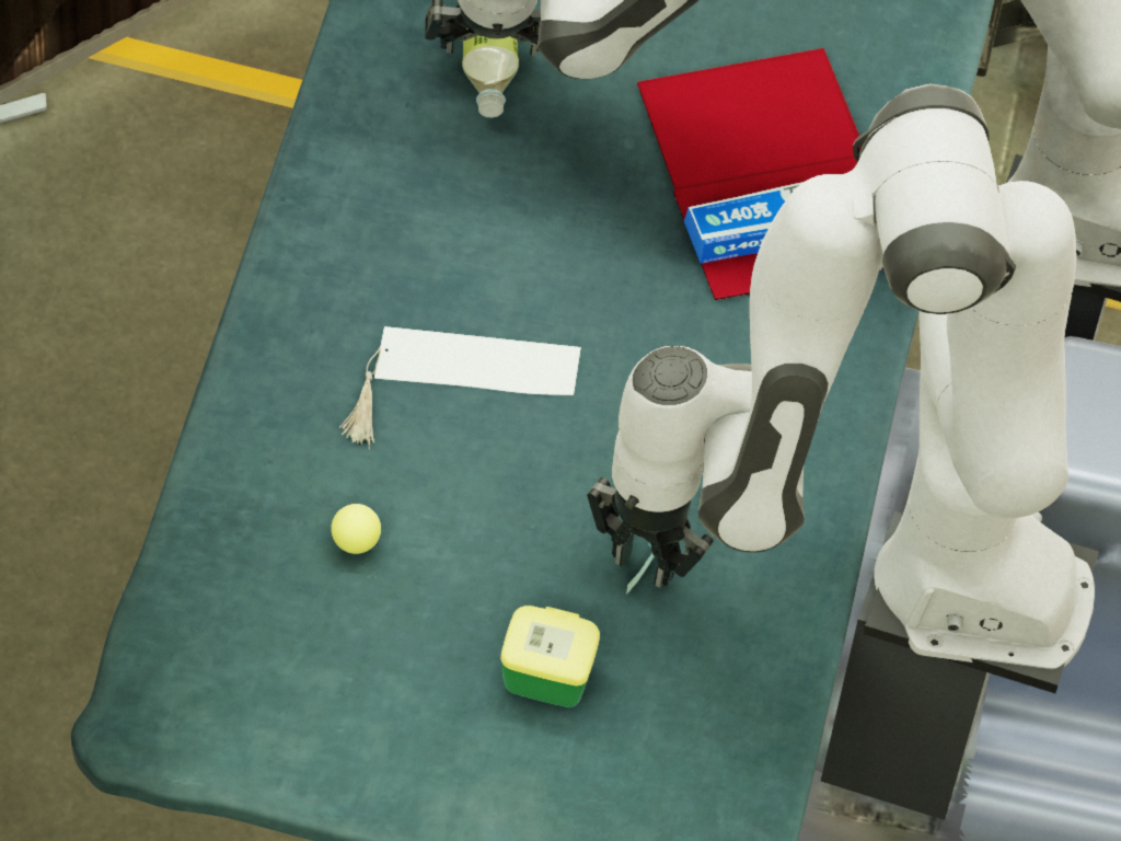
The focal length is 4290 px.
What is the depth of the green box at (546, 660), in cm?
424.4
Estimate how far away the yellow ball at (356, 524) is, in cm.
437.6
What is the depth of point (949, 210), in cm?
376.6
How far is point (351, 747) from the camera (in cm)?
423.0
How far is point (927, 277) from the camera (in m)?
3.759
